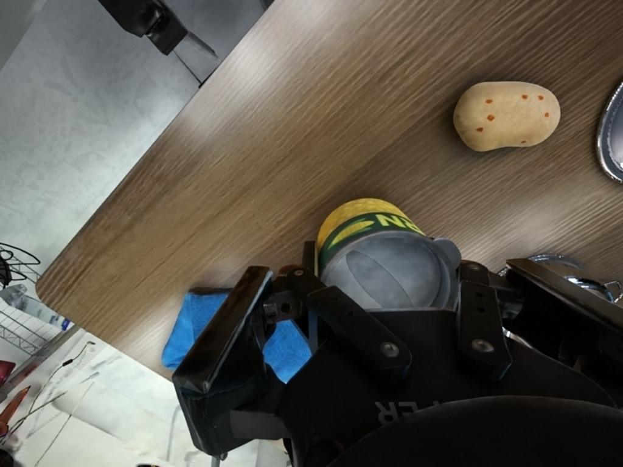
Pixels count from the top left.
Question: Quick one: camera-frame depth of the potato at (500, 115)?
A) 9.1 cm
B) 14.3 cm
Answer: B

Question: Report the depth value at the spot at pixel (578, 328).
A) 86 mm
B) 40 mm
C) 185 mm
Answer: A

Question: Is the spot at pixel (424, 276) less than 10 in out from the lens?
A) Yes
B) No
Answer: A

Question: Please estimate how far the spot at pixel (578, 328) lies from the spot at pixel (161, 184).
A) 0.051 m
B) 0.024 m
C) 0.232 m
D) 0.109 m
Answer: C

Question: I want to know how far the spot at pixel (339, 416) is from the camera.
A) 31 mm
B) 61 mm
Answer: B

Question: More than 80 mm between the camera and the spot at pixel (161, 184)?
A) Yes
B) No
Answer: A

